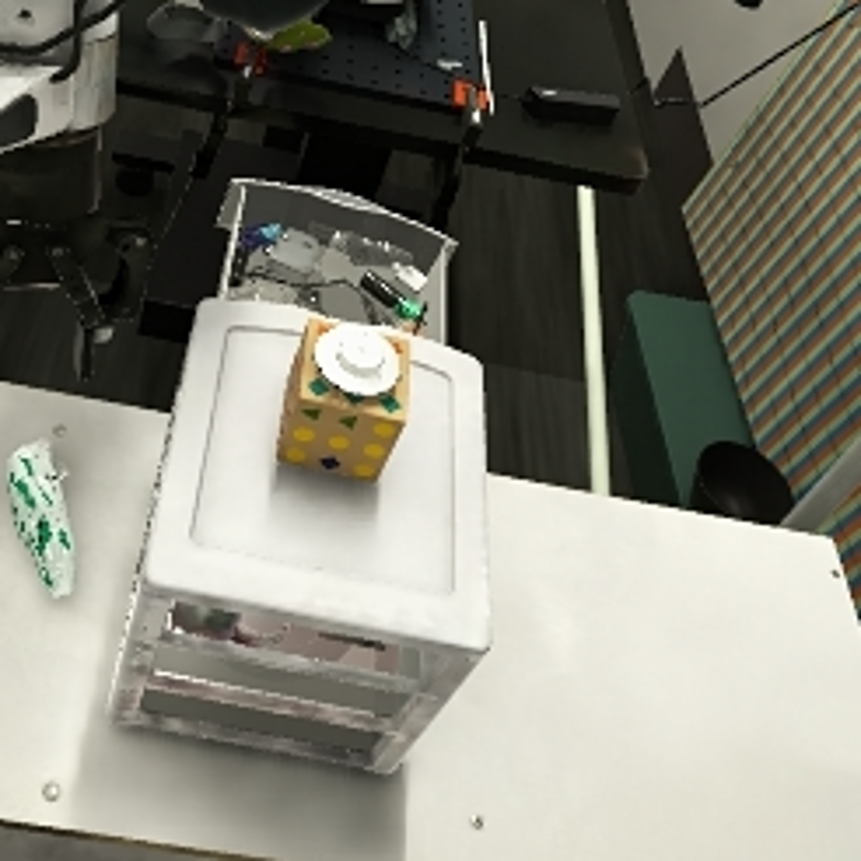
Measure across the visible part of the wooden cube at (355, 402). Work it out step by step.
Real size ≈ 6.3 cm
Endpoints: (287, 387), (405, 413)
Apparent size = √((405 − 287)² + (413 − 387)²) = 121 px
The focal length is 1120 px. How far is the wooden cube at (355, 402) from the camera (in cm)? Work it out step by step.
Depth = focal length × real size / apparent size = 1120 × 6.3 / 121 = 58.3 cm
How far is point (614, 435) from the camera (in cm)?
204.8
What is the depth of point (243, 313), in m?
0.680
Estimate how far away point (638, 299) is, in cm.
201.9
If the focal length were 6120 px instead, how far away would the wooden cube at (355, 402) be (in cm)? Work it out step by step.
Depth = focal length × real size / apparent size = 6120 × 6.3 / 121 = 318.6 cm
